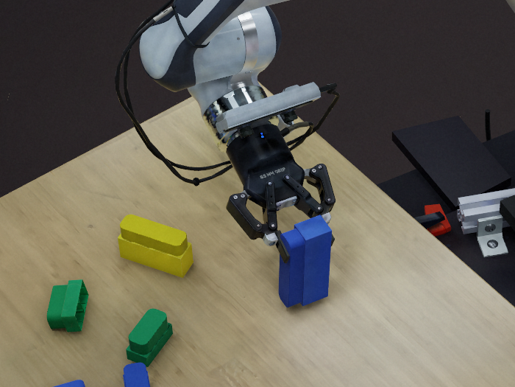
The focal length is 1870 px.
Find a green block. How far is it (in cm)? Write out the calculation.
Position in the image: (151, 344)
Opposite edges: (131, 360), (166, 314)
Size in pixels = √((166 - 131)² + (360 - 314)²) = 58 px
Real size ≈ 7.3 cm
Distance from the camera = focal length · real size / size in pixels = 1870 · 7.3 / 58 = 235.4 cm
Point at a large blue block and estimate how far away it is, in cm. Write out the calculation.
Position in the image: (307, 242)
Opposite edges: (279, 260), (330, 262)
Size in pixels = √((330 - 279)² + (262 - 260)²) = 51 px
Real size ≈ 6.5 cm
Distance from the camera = focal length · real size / size in pixels = 1870 · 6.5 / 51 = 238.3 cm
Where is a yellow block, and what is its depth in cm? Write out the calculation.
Position in the image: (171, 254)
Opposite edges: (120, 233), (192, 257)
Size in pixels = √((192 - 120)² + (257 - 233)²) = 76 px
Real size ≈ 10.0 cm
Distance from the camera = focal length · real size / size in pixels = 1870 · 10.0 / 76 = 246.1 cm
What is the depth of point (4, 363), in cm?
238.0
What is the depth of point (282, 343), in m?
2.40
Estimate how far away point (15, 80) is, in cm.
389.5
